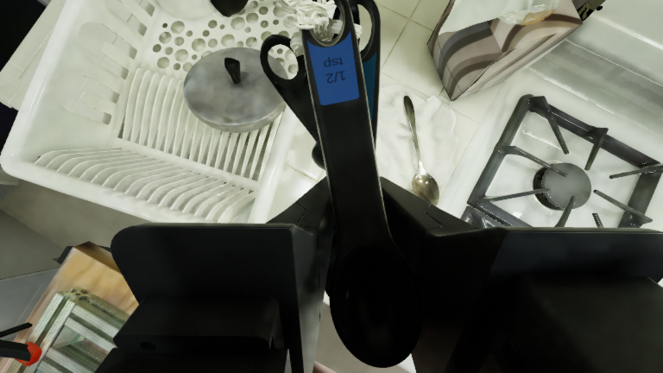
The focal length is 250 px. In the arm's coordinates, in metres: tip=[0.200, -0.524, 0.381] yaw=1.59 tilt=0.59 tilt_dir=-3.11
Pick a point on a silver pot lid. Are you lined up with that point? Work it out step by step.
Silver pot lid: at (224, 89)
Spot straight below the gripper: (339, 203)
Error right in the image ≈ -0.169 m
Error up in the image ≈ 0.163 m
Image right, in the arm's axes = (cos(yaw), sin(yaw)) = (cos(1.59), sin(1.59)) = (-0.019, 1.000)
Image up, in the arm's axes = (-sin(yaw), cos(yaw)) = (-1.000, -0.019)
Move = error right * image right + error up * image up = -0.169 * (-0.019, 1.000) + 0.163 * (-1.000, -0.019) = (-0.160, -0.172) m
Goal = tip + move = (0.200, -0.524) + (-0.160, -0.172) = (0.040, -0.696) m
Distance to move = sqrt((-0.160)^2 + (-0.172)^2) = 0.235 m
Lined up (within 0.02 m)? 0.235 >= 0.02, so no
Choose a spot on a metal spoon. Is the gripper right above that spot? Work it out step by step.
Metal spoon: at (426, 187)
Spot straight below the gripper: (339, 203)
Error right in the image ≈ 0.142 m
Error up in the image ≈ 0.027 m
Image right, in the arm's axes = (cos(yaw), sin(yaw)) = (cos(1.59), sin(1.59)) = (-0.019, 1.000)
Image up, in the arm's axes = (-sin(yaw), cos(yaw)) = (-1.000, -0.019)
Move = error right * image right + error up * image up = 0.142 * (-0.019, 1.000) + 0.027 * (-1.000, -0.019) = (-0.030, 0.141) m
Goal = tip + move = (0.200, -0.524) + (-0.030, 0.141) = (0.170, -0.383) m
Distance to move = sqrt((-0.030)^2 + 0.141^2) = 0.144 m
Lined up (within 0.02 m)? 0.144 >= 0.02, so no
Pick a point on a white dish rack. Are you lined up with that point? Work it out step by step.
White dish rack: at (135, 175)
Spot straight below the gripper: (339, 203)
Error right in the image ≈ -0.271 m
Error up in the image ≈ 0.034 m
Image right, in the arm's axes = (cos(yaw), sin(yaw)) = (cos(1.59), sin(1.59)) = (-0.019, 1.000)
Image up, in the arm's axes = (-sin(yaw), cos(yaw)) = (-1.000, -0.019)
Move = error right * image right + error up * image up = -0.271 * (-0.019, 1.000) + 0.034 * (-1.000, -0.019) = (-0.029, -0.272) m
Goal = tip + move = (0.200, -0.524) + (-0.029, -0.272) = (0.171, -0.796) m
Distance to move = sqrt((-0.029)^2 + (-0.272)^2) = 0.274 m
Lined up (within 0.02 m)? 0.274 >= 0.02, so no
